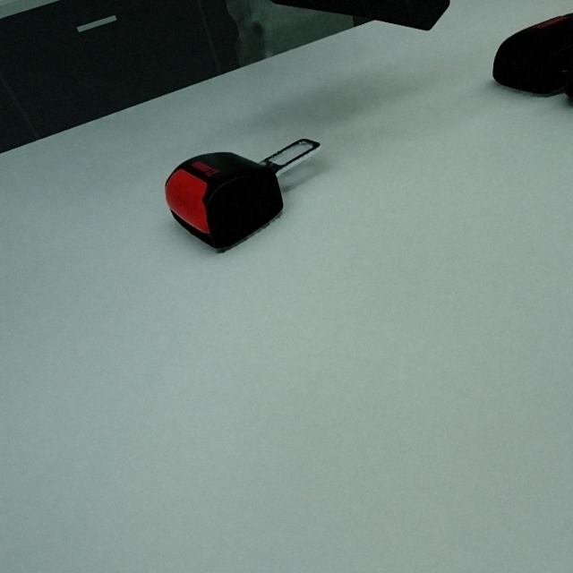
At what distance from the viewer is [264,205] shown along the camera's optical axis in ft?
0.713

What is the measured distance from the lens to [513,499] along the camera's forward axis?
0.109 meters

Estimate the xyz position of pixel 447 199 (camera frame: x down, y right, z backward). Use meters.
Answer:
(-0.041, 0.075, -0.208)

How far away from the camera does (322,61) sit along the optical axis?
41.7 cm

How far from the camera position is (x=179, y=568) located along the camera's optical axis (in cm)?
11.4

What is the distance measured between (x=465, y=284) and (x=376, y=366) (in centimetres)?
5.0

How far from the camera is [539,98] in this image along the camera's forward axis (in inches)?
10.41

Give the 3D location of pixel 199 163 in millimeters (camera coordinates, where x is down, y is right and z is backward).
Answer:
(-62, -44, -223)

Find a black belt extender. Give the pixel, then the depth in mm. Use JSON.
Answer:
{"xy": [219, 216], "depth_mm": 205}

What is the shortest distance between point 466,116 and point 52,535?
0.930 feet

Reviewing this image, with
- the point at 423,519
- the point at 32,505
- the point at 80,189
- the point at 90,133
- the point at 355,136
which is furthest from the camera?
the point at 90,133

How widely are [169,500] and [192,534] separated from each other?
13mm

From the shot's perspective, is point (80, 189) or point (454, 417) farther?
point (80, 189)

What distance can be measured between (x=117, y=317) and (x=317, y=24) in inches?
28.00

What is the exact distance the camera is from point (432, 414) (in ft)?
0.426

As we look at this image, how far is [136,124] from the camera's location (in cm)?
39.8

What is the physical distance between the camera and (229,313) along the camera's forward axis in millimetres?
182

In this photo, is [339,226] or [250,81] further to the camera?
[250,81]
